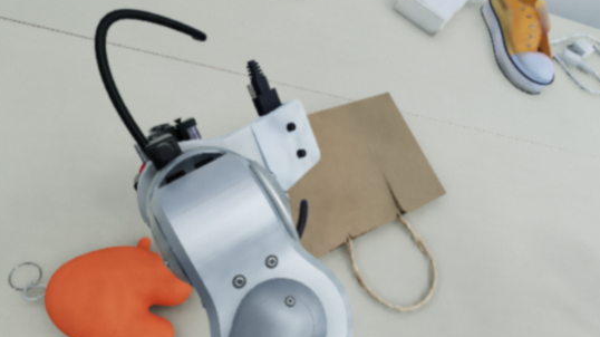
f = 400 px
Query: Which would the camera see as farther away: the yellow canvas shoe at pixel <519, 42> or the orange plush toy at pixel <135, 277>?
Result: My answer is the yellow canvas shoe.
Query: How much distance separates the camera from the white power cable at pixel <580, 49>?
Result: I'd estimate 0.800 metres.
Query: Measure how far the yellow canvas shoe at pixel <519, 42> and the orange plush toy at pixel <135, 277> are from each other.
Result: It comes to 0.706 metres.
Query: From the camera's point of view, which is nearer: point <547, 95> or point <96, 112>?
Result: Point <96, 112>.
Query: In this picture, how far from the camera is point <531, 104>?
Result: Around 0.689 metres.
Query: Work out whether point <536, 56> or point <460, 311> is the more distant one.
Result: That's point <536, 56>.
